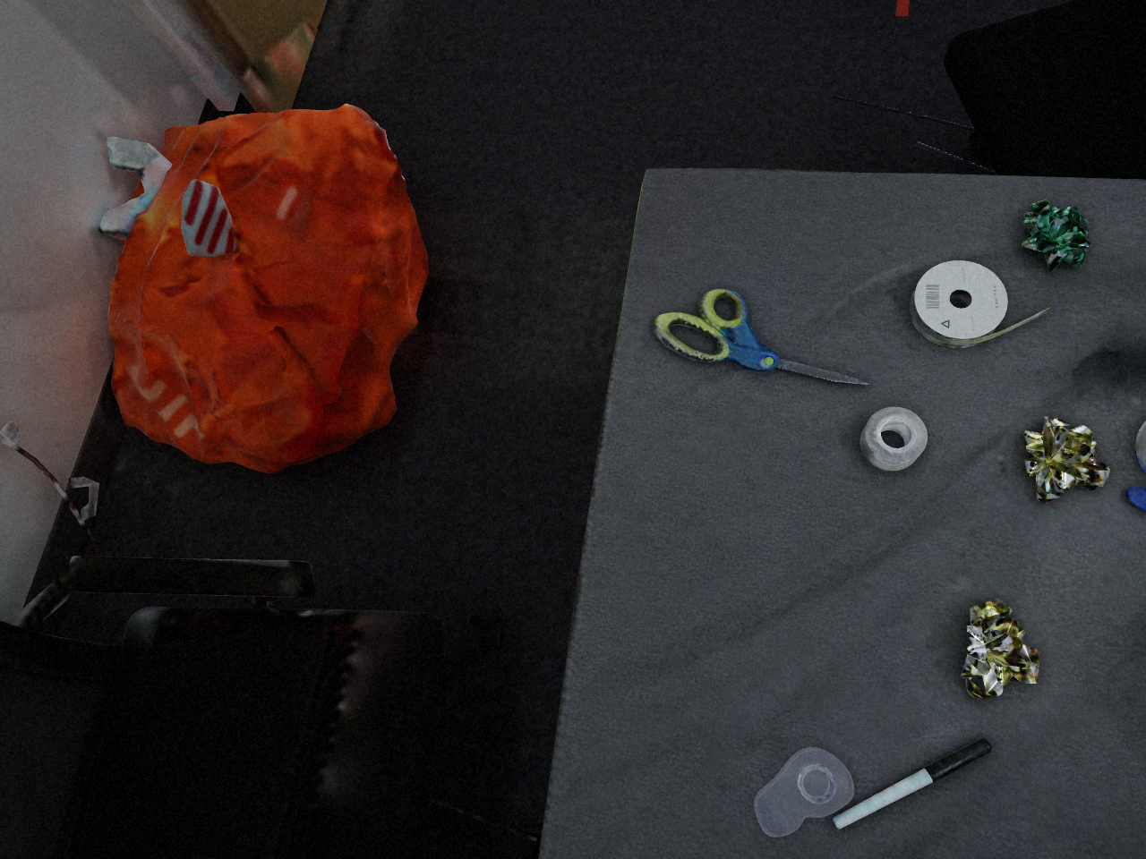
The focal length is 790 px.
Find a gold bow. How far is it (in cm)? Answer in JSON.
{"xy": [990, 650], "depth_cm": 63.7}
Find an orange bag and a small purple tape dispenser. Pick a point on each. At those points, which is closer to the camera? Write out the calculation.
Orange bag: at (269, 240), depth ≈ 142.2 cm
Small purple tape dispenser: at (802, 787), depth ≈ 63.5 cm
Comparison: 63.5 < 142.2
Answer: small purple tape dispenser
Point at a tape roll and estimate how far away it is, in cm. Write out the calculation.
Location: (869, 449)
Edge pixels: (875, 466), (911, 411)
Apparent span = √((911 - 875)² + (466 - 411)²) = 66 px
Real span ≈ 5.8 cm
Distance = focal length · real span / apparent span = 790 · 5.8 / 66 = 69.4 cm
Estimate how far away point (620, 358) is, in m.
0.81
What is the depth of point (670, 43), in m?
1.82
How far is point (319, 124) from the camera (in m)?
1.47
